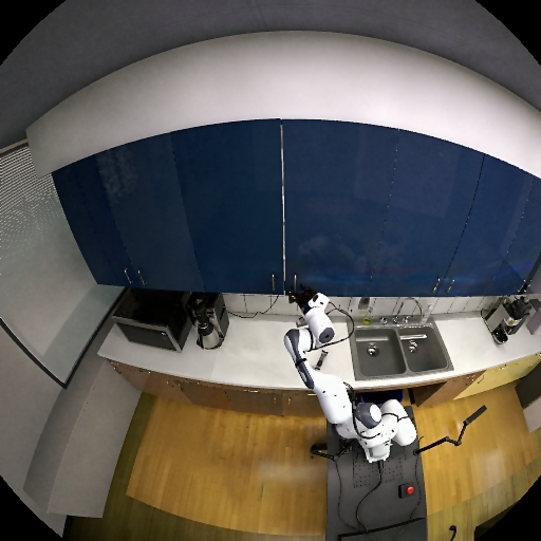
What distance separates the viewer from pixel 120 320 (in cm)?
140.8

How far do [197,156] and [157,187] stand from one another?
236 mm

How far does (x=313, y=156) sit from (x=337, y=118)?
176 millimetres

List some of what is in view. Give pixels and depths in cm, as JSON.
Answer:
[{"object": "blue cabinet door", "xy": [338, 163], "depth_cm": 77.7}, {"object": "cupboard door", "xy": [89, 212], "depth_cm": 98.9}]

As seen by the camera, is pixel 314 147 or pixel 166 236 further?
pixel 166 236

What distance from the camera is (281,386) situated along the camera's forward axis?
4.455ft

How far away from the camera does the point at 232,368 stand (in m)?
1.474

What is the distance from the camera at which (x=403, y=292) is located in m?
1.120

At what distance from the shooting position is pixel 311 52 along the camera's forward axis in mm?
549

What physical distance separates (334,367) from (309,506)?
1.312 meters

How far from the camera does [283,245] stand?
1041 millimetres

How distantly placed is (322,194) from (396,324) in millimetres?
1364

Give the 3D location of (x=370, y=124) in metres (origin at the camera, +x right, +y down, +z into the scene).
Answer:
(0.356, -0.522, 0.667)

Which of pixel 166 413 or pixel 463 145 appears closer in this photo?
pixel 463 145

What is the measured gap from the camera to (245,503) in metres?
1.236

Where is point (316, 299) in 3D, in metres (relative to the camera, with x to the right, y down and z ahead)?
(0.188, 0.119, 0.938)

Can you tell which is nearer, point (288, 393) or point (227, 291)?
point (227, 291)

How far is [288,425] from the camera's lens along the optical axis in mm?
1842
